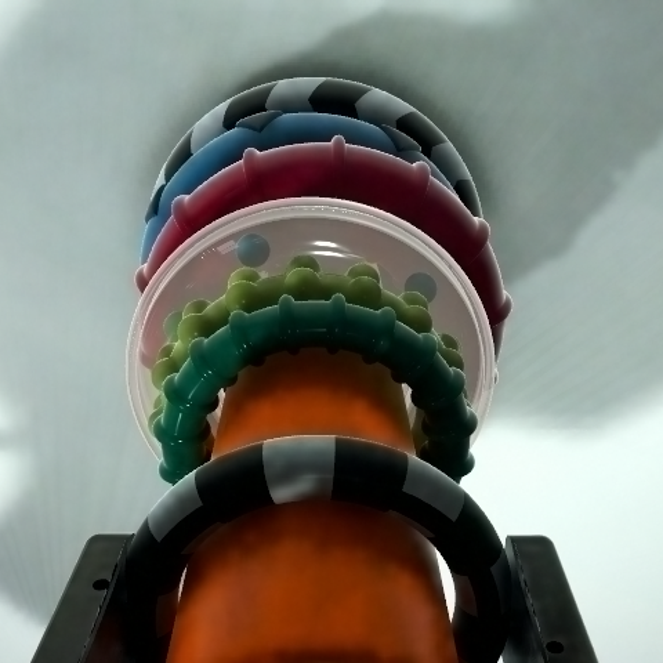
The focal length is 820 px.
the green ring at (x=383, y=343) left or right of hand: Right.
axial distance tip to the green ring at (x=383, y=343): 26 mm.
